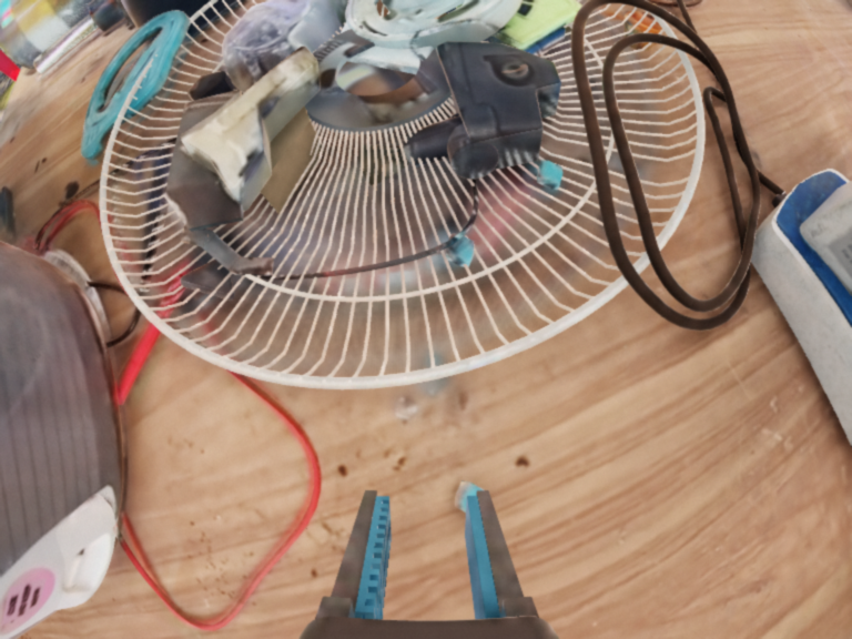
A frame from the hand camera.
The lateral move that lines the hand up with the dark plastic housing near (499, 133) is 32 millimeters right.
Seen from the wrist camera, the white wire fan guard near (331, 113) is offset from the fingertips by 47 millimeters left.
The gap between the jaw tips and point (500, 27) is about 238 millimeters.
Looking down the gripper's axis, the fingertips are behind the dark plastic housing near (499, 133) by 79 millimeters.
Measured in the wrist cam image, point (162, 69)'s vertical distance from the end effector's aim line is 202 millimeters up.
Relative to where the gripper currently aims, point (589, 303) lies 57 millimeters right and 60 millimeters up.
The lateral shift required before the jaws line up with point (162, 69) is 171 millimeters left.
